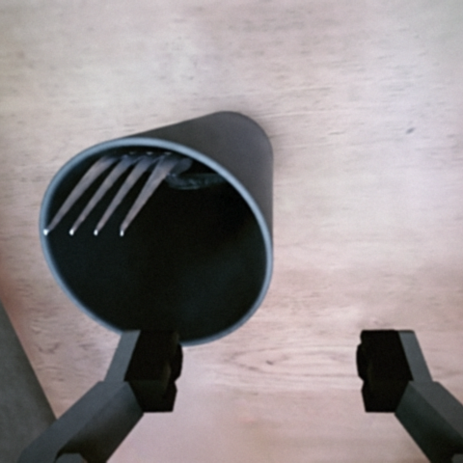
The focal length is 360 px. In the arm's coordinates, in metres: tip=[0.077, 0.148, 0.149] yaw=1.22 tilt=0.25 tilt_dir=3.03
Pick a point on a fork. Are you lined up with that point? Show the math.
Fork: at (163, 169)
Where the gripper would land: (286, 172)
Offset right in the picture ≈ -0.031 m
Offset up in the picture ≈ 0.048 m
Picture right, in the arm's axes = (cos(yaw), sin(yaw)) = (cos(1.22), sin(1.22)) = (0.344, 0.939)
Picture up, in the arm's axes = (-sin(yaw), cos(yaw)) = (-0.939, 0.344)
Move = offset right × picture right + offset up × picture up = -0.031 × (0.344, 0.939) + 0.048 × (-0.939, 0.344) = (-0.056, -0.013) m
Target = tip + move = (0.077, 0.148) + (-0.056, -0.013) = (0.021, 0.135) m
Length of the move = √((-0.056)² + (-0.013)²) = 0.057 m
Lined up (within 0.02 m)? 0.057 ≥ 0.02, so no
